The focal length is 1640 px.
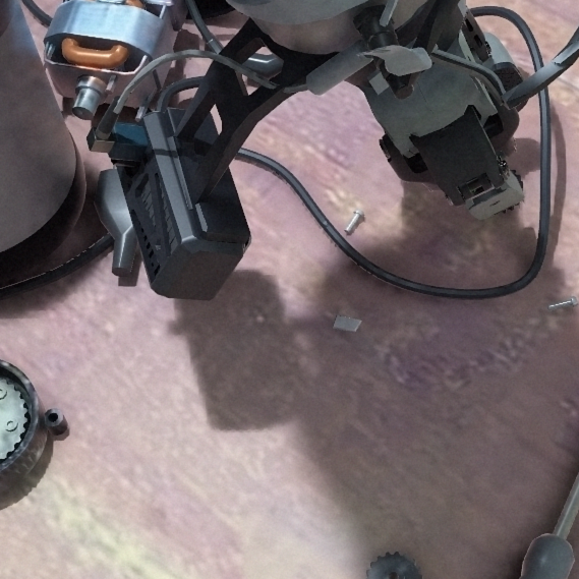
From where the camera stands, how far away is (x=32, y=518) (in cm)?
64.2

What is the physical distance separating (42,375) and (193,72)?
0.164 meters

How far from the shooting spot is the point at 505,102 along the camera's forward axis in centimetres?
54.5

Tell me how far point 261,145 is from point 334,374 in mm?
121

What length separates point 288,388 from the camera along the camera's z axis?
0.658 m

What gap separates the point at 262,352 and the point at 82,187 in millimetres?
111

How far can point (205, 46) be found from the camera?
0.755m

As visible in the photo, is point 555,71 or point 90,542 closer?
point 555,71

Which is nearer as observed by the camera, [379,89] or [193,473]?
[379,89]

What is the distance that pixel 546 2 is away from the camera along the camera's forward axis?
744 mm

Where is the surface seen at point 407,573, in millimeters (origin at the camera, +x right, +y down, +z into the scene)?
(43, 104, 605)

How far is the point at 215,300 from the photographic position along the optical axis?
68.4cm

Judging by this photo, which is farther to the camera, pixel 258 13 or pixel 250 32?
pixel 250 32

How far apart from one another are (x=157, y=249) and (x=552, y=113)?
20.9 cm

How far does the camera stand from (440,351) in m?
0.659

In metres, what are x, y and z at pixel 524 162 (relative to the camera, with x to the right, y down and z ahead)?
(0.101, -0.054, 0.701)

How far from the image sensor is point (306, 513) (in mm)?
630
